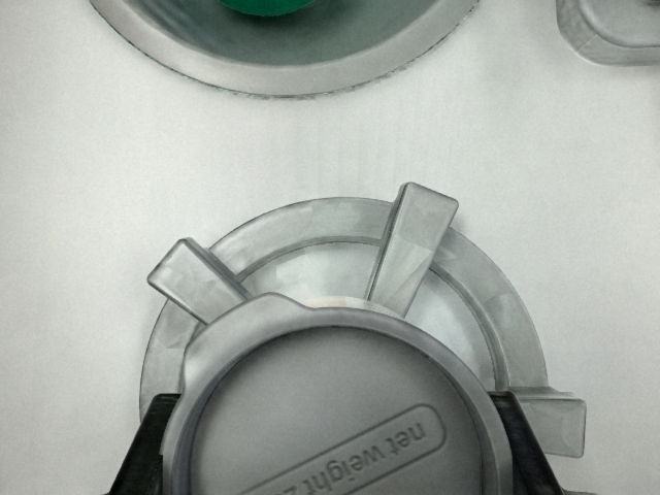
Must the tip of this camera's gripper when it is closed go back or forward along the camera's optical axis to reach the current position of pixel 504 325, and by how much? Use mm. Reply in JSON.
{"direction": "forward", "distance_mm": 52}

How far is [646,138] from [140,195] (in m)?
0.174

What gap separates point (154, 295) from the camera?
19.8 cm

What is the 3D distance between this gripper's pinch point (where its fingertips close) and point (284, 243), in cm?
6.7

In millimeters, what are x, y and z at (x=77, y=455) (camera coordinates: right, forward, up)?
(-85, 197, -70)

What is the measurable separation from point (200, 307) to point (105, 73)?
91mm

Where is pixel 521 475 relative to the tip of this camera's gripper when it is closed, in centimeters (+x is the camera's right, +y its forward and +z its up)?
(3.3, -3.3, -0.2)

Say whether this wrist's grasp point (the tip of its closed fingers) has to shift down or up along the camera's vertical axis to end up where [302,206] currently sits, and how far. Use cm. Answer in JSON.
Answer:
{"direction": "up", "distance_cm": 5.1}

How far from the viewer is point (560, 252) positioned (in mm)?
198

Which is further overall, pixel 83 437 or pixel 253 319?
pixel 83 437

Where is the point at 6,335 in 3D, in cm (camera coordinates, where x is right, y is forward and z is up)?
(-11.0, 19.8, -3.0)

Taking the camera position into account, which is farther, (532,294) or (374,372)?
(532,294)

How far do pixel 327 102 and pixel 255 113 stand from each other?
0.025 metres

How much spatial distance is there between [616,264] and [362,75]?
10.7cm

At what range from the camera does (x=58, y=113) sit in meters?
0.200

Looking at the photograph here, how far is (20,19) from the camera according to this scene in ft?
0.661

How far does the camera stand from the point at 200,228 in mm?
199

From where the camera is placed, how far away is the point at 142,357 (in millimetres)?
198

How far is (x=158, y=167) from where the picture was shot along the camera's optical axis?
0.655 ft

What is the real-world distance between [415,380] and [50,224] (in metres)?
0.144

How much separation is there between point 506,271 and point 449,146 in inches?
1.85

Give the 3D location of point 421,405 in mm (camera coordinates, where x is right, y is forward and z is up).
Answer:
(18, 115, -31)

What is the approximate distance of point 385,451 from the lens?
11.4 cm

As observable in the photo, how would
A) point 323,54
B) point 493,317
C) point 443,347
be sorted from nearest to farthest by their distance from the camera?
point 443,347, point 493,317, point 323,54

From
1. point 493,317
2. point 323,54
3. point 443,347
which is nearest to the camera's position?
point 443,347

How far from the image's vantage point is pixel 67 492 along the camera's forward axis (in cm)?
19.6
